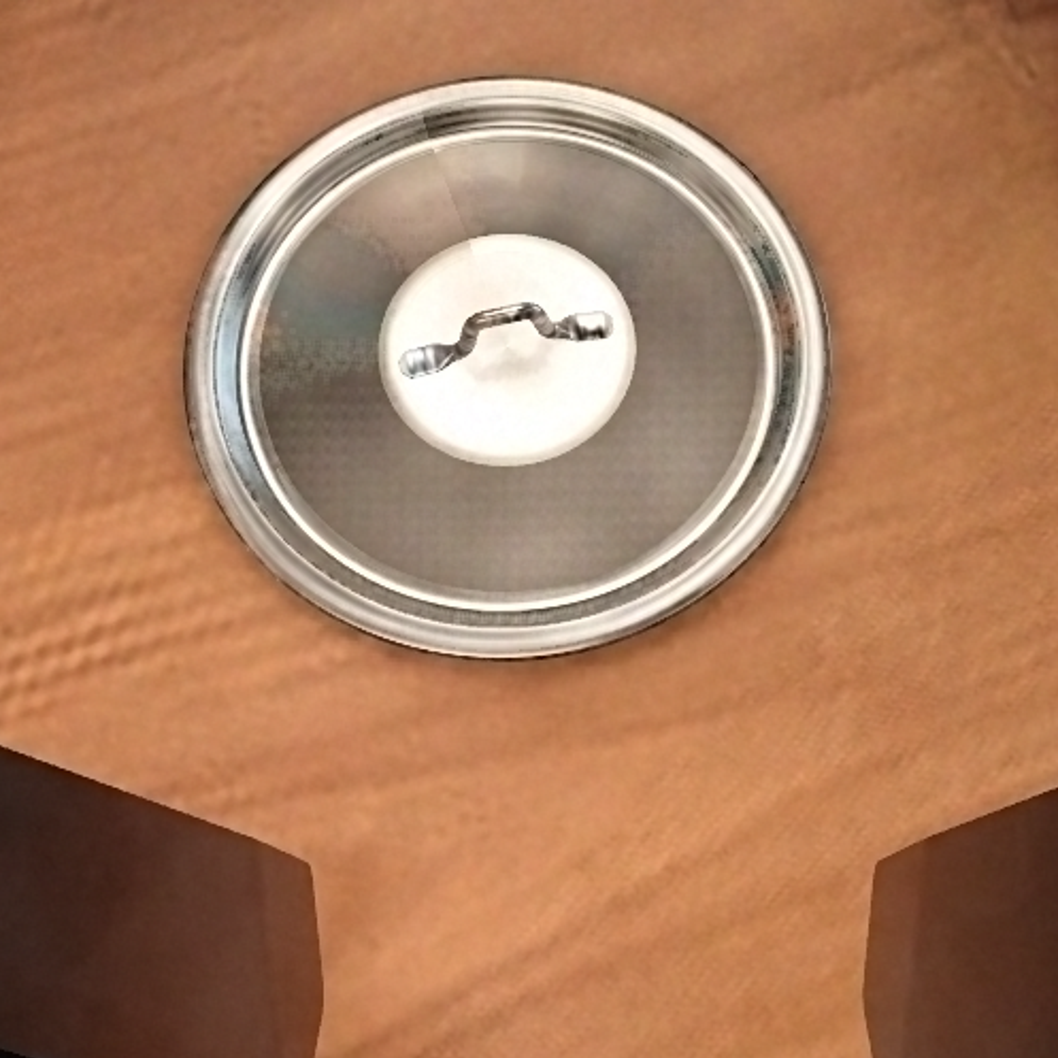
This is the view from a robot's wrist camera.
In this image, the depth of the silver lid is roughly 283 mm.
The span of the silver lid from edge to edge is 100 mm.
